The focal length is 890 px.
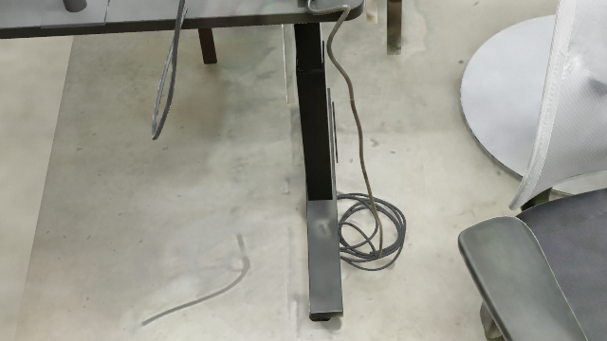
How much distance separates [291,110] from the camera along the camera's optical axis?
209.9 centimetres

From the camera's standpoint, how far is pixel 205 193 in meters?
1.950

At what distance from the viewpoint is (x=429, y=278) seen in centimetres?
177.9

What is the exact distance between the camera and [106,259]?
185.1 centimetres

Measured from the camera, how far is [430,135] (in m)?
2.023

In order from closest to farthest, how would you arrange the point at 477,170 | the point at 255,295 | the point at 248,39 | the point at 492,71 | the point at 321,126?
the point at 321,126
the point at 255,295
the point at 477,170
the point at 492,71
the point at 248,39

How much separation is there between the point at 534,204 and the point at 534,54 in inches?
31.30

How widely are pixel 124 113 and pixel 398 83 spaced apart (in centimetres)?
66.1

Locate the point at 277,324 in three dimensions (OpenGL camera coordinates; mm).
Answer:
(-51, -300, -1729)

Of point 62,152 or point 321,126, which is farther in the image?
point 62,152

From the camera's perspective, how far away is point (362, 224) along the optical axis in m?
1.872

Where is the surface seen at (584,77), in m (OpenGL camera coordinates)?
(0.363, 0.121, -1.147)

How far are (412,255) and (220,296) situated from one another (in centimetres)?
39.8

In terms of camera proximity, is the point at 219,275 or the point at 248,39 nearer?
the point at 219,275

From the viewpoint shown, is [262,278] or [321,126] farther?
[262,278]

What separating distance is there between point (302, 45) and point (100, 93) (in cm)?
82.3

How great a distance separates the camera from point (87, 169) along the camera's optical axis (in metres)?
2.015

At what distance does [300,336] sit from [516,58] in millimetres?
903

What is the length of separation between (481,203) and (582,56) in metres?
0.800

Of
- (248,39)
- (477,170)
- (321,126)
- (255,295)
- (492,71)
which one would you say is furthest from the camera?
(248,39)

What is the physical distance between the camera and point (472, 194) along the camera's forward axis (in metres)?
1.908

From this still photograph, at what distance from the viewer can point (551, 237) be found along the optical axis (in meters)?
1.335

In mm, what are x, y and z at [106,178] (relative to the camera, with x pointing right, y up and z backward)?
(-442, -18, -1994)
